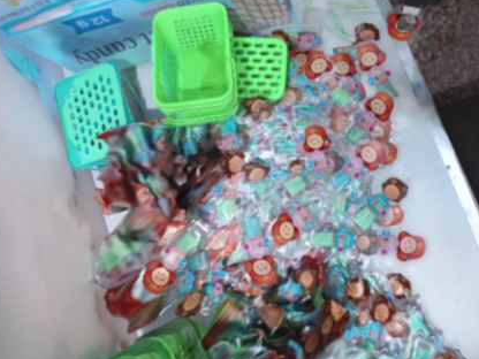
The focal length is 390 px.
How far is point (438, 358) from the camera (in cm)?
73.3
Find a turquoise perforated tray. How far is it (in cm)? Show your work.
Location: (94, 154)
Endpoints: (84, 70), (102, 158)
Span in the image = √((102 - 84)² + (158 - 70)²) = 90 px
Physical span ≈ 19.6 cm
Depth = focal length × physical span / span in the image = 390 × 19.6 / 90 = 84.9 cm
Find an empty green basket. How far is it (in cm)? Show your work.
Location: (211, 65)
Endpoints: (152, 62), (230, 56)
Span in the image = √((230 - 152)² + (62 - 56)²) = 78 px
Physical span ≈ 14.1 cm
Depth = focal length × physical span / span in the image = 390 × 14.1 / 78 = 70.5 cm
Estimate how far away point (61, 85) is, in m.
0.820
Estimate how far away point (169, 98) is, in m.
0.731
